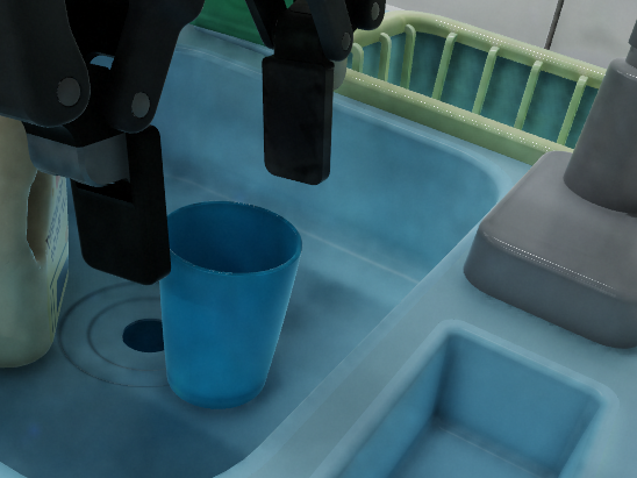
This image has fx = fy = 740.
[request] Compute the depth of the surface at (247, 475) in camera coordinates. Measure in m. Answer in JSON.
[reply] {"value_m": 0.130}
[request] What depth does the camera see the blue cup located at (230, 319) at (m)? Answer in JSON.
[reply] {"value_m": 0.204}
[request] From the camera's point of view, which is nearer: the grey toy faucet located at (588, 252) or the yellow green dish rack located at (477, 133)? Answer in JSON.
[reply] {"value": "grey toy faucet"}
[request] The surface at (283, 150) is how far from the camera (m)? Answer in JSON.
[reply] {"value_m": 0.237}
[request] What's the depth of the surface at (171, 168) in this frame (m)? Answer in JSON.
[reply] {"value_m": 0.346}
